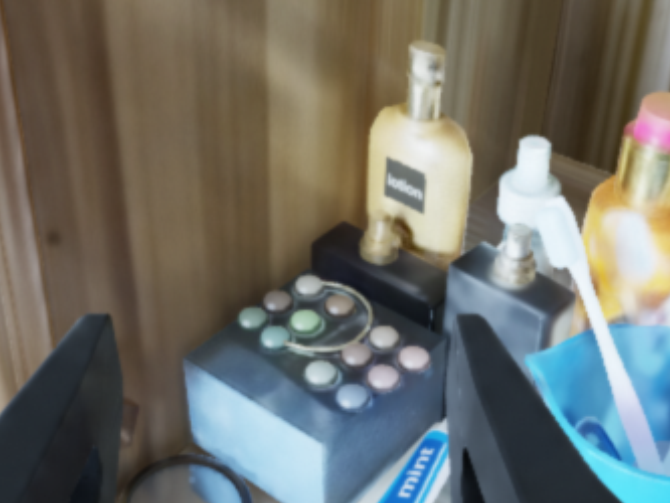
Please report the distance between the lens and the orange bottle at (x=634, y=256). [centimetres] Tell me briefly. 52.1 centimetres, roughly.
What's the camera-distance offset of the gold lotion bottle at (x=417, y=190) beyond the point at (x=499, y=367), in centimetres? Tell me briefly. 49.2 centimetres more distance.
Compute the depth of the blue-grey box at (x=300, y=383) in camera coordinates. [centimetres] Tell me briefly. Roughly 56.1 centimetres from the viewpoint.
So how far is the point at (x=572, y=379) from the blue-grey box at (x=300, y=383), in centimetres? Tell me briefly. Roughly 13.6 centimetres in a straight line.
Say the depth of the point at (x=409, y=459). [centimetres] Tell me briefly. Roughly 57.8 centimetres from the viewpoint.
